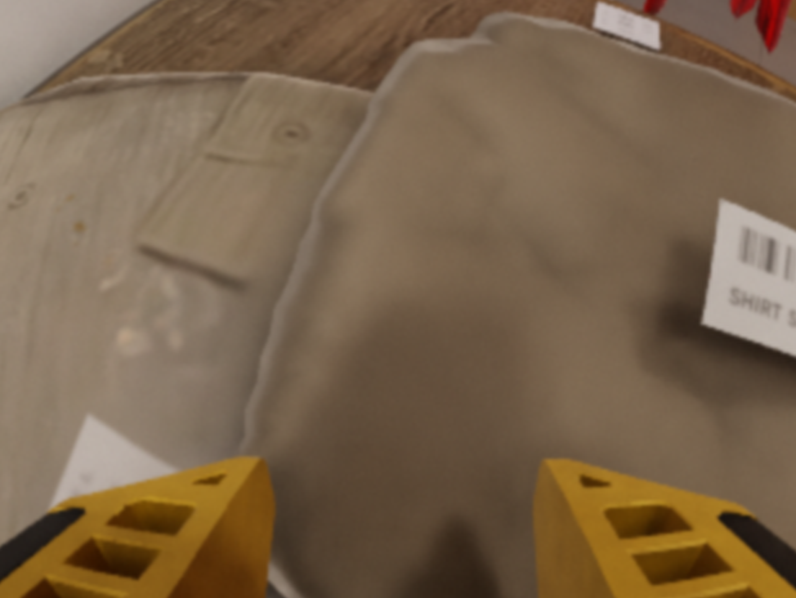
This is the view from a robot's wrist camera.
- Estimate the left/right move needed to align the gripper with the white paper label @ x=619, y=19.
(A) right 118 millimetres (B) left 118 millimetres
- A
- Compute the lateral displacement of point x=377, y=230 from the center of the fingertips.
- left 9 millimetres
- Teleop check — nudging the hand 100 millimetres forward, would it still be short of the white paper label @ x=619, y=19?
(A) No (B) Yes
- B
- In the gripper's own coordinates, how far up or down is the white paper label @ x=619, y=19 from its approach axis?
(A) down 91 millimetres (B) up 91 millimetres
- B
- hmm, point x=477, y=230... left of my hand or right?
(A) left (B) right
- B
